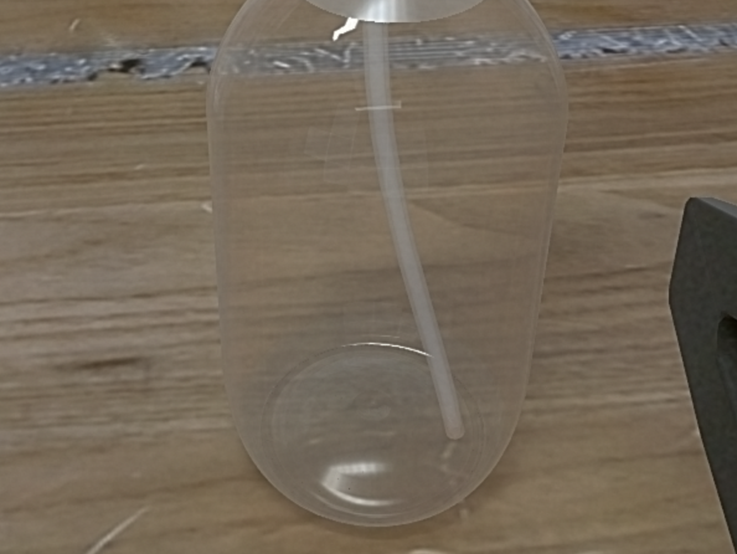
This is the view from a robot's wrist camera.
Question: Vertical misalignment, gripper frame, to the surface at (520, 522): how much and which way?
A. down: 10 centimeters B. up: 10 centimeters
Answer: A.

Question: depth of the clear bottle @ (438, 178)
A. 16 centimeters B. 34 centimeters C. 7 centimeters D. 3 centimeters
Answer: A.

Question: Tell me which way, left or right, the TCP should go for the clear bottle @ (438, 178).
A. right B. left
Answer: A.

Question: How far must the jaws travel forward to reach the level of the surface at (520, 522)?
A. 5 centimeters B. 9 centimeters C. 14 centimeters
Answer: A.

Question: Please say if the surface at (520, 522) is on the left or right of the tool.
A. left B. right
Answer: B.

